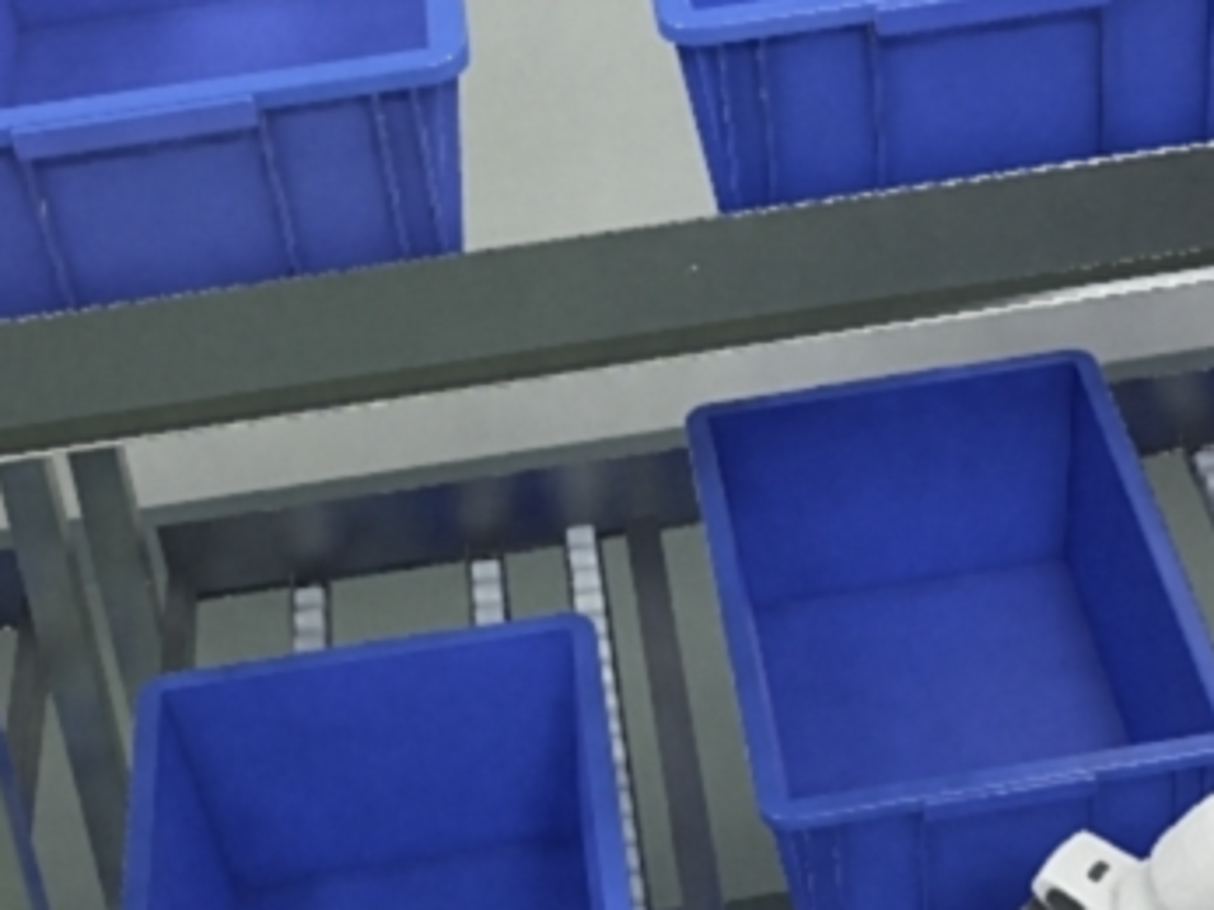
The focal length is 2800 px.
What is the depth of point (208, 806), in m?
2.303
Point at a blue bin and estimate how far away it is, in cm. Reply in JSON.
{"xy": [942, 607], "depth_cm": 255.9}
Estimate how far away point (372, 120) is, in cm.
157.4
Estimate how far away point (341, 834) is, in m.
2.334
